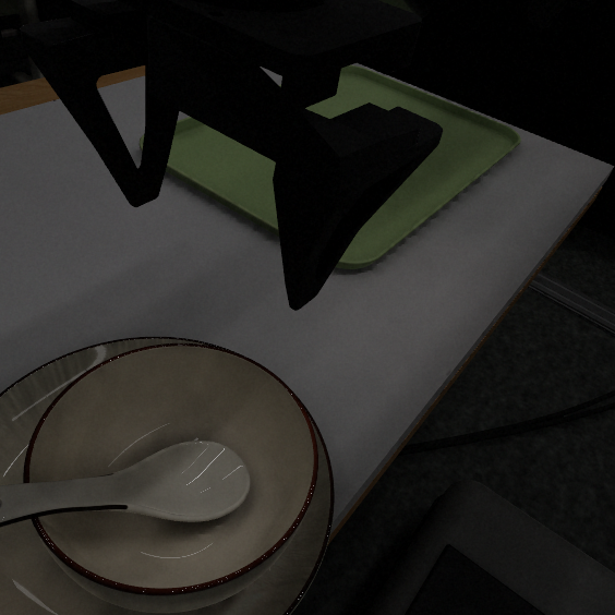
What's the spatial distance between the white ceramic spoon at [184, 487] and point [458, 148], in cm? 51.0
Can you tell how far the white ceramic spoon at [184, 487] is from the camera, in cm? 26.4
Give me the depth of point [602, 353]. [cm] 133.8
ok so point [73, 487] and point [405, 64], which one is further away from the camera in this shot point [73, 487]
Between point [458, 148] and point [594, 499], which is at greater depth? point [594, 499]
